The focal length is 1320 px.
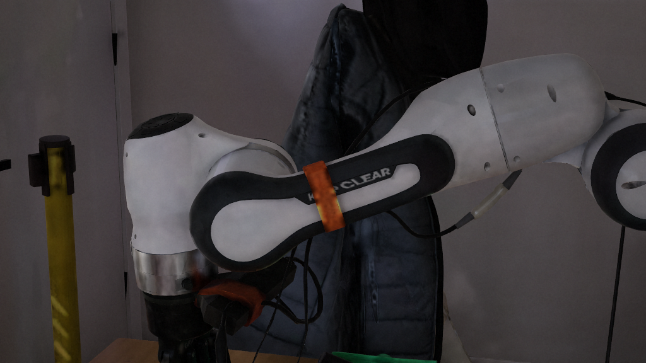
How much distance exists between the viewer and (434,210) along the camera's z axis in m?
2.27

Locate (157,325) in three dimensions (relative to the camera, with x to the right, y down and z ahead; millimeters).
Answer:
(-175, 152, 1391)

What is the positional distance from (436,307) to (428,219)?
6.05 inches

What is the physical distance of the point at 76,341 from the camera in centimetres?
310.7

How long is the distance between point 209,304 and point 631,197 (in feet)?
1.41

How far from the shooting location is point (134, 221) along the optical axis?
1.36 metres

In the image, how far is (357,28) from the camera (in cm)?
216.9

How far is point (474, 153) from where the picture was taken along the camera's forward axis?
1282mm

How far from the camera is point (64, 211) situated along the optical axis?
3.02 meters

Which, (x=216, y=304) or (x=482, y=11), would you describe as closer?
(x=216, y=304)

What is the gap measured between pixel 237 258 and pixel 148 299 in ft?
0.56

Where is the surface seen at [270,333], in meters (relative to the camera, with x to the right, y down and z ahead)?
(-0.086, 0.249, 2.154)

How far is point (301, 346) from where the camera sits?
2.14 m

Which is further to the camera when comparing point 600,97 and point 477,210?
point 477,210

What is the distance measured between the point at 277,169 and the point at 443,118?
0.569 feet

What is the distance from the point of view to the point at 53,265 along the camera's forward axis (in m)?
3.05

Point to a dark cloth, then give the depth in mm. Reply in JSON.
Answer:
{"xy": [357, 229], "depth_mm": 2216}

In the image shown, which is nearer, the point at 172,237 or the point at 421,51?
the point at 172,237

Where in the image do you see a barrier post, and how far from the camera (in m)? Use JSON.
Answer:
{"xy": [52, 163], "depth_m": 2.983}
